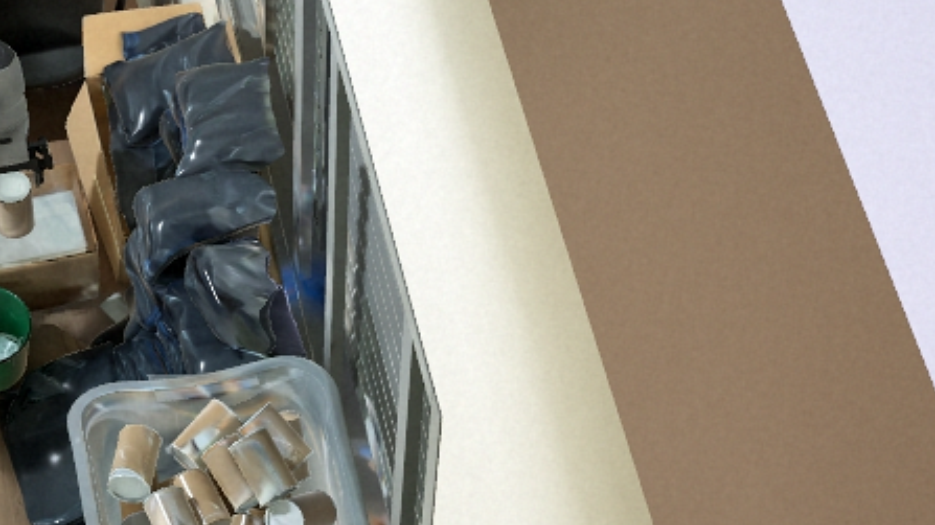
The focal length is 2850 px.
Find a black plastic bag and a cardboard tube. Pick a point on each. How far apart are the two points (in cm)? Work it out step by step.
Black plastic bag: at (235, 277), depth ≈ 434.2 cm
Cardboard tube: at (141, 469), depth ≈ 417.1 cm
Gap in the image plane ≈ 30.9 cm
Depth gap = 434.2 - 417.1 = 17.1 cm
Straight-line distance = sqrt(gap in the image plane^2 + depth gap^2) = sqrt(30.9^2 + 17.1^2) = 35.3 cm
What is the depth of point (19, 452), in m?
4.53
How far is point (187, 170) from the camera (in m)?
4.50
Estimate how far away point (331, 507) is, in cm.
418.2
